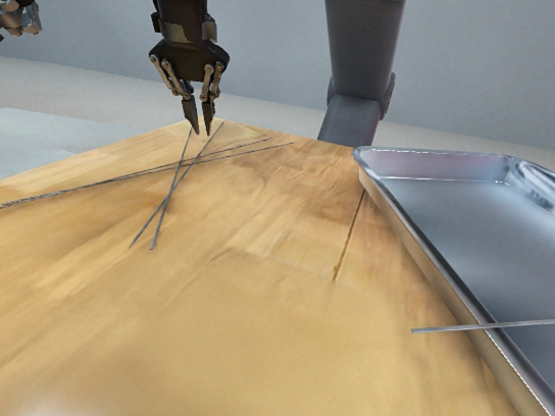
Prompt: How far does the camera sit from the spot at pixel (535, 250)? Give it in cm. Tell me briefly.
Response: It's about 27.7 centimetres away.

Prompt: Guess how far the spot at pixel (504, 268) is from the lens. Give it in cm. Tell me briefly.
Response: It's about 25.1 centimetres away.

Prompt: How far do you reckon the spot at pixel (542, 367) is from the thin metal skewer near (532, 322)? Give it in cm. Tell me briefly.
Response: Best guess: 5.5 centimetres.

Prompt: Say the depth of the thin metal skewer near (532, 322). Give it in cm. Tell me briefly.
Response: About 15.0 centimetres.

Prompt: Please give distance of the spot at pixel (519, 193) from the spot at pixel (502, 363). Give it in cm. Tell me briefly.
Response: Estimated: 34.7 centimetres.

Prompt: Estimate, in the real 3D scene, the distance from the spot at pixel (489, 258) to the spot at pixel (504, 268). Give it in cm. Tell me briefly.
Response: Best guess: 1.5 centimetres.

